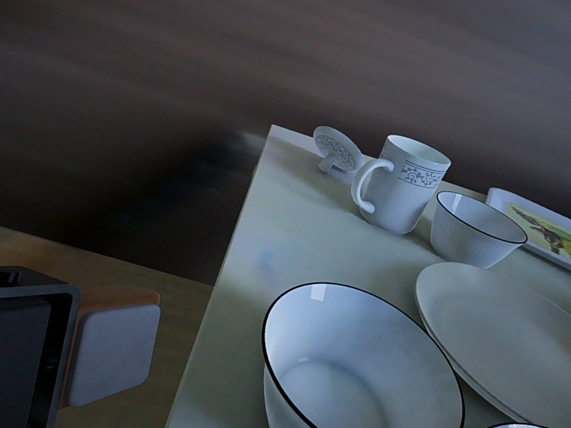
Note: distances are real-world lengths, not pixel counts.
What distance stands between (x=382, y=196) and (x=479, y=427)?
0.862 ft

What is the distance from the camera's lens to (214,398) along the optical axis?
0.230m

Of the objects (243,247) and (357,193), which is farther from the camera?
(357,193)

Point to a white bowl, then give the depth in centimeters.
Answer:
(454,213), 52.3 centimeters

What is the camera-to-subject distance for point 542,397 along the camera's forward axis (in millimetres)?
308

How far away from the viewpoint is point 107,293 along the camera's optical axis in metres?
0.111

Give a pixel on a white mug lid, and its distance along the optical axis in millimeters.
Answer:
[349,155], 572 millimeters

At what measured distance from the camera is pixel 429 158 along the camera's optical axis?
50.3 centimetres

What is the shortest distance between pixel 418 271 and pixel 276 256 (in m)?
0.165

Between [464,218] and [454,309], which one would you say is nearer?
[454,309]

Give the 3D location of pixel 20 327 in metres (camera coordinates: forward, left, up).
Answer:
(0.084, 0.054, -0.023)

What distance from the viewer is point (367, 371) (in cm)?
26.2

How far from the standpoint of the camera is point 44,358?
0.303ft

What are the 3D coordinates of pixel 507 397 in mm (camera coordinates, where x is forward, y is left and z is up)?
(295, -166, -137)

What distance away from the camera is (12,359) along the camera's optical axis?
8.3 centimetres

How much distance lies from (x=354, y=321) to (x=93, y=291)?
0.187m

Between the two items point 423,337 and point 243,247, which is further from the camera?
point 243,247

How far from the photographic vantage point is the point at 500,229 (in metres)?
0.499

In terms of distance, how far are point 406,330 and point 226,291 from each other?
0.136m
